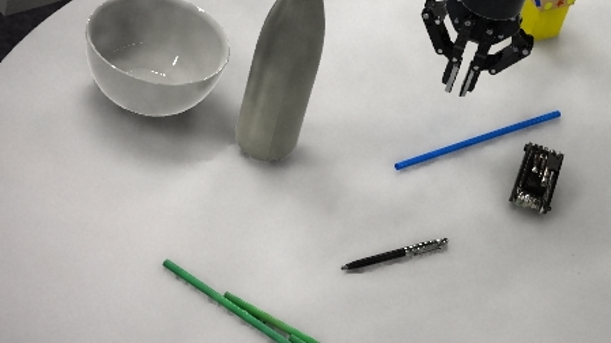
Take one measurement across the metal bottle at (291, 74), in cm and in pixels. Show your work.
Real size ≈ 6.7 cm
Edges: (251, 64), (314, 80)
Apparent size = √((314 − 251)² + (80 − 64)²) = 65 px
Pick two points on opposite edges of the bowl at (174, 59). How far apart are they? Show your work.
Real size ≈ 15.3 cm
Edges: (87, 54), (229, 54)
Apparent size = 229 − 87 = 142 px
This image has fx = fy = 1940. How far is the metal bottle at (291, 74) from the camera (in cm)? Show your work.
Depth = focal length × real size / apparent size = 1940 × 6.7 / 65 = 200.0 cm
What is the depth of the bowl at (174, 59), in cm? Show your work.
Depth = focal length × real size / apparent size = 1940 × 15.3 / 142 = 209.0 cm
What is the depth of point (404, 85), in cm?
224.9
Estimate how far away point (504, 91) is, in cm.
229.0
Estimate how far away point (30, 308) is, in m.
1.84
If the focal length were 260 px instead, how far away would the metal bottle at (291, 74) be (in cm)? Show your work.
Depth = focal length × real size / apparent size = 260 × 6.7 / 65 = 26.8 cm
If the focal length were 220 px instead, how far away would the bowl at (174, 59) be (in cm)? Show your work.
Depth = focal length × real size / apparent size = 220 × 15.3 / 142 = 23.7 cm
